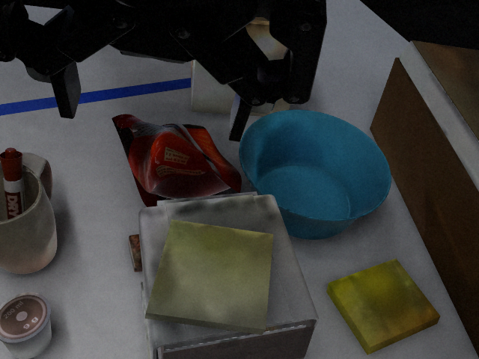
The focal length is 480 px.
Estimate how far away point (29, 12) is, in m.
0.813
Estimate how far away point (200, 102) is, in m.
0.676
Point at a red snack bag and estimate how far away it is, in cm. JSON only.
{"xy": [169, 166], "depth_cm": 50.6}
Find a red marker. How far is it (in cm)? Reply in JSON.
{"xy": [18, 198], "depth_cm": 44.4}
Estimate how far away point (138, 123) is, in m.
0.560
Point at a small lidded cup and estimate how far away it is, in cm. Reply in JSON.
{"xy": [34, 324], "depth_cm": 39.6}
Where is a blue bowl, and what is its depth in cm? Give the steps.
Pixel: (342, 188)
Opposite edges: (267, 114), (357, 218)
Size in the image = sqrt((357 - 267)^2 + (218 - 114)^2) = 138 px
Real size: about 16.6 cm
Depth = focal length * real size / size in the image = 480 * 16.6 / 138 = 57.7 cm
